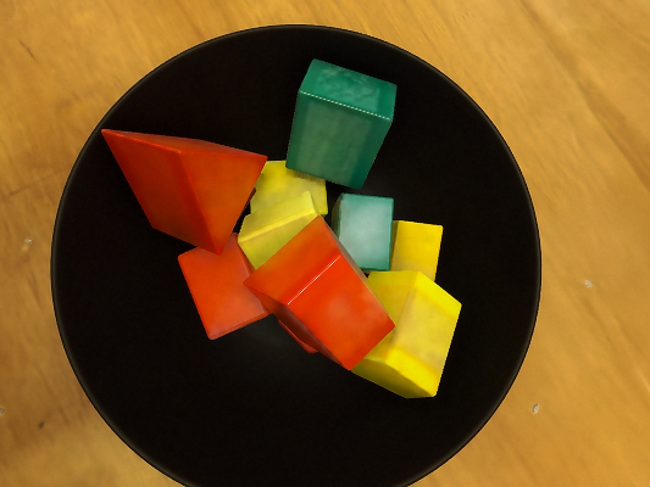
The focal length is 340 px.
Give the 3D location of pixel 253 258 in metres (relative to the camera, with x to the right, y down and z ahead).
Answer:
(-0.030, 0.006, 0.139)

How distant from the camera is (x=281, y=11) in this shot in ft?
0.67

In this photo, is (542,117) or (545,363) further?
(542,117)

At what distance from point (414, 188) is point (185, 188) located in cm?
11.3

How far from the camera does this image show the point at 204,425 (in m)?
0.13

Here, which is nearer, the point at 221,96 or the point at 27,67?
the point at 221,96

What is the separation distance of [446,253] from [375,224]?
0.139 ft

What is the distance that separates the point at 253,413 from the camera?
14.5 centimetres

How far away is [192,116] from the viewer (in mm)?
146

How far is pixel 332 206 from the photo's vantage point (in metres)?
0.19

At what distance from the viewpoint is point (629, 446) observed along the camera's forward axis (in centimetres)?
18.9

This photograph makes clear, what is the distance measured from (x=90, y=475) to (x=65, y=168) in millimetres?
157

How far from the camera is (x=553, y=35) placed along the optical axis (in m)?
0.22

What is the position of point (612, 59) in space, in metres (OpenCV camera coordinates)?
(0.184, -0.118, 0.222)

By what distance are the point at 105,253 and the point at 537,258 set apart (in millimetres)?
165

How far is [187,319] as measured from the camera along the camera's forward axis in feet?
0.53

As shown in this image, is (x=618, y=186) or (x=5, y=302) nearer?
(x=5, y=302)
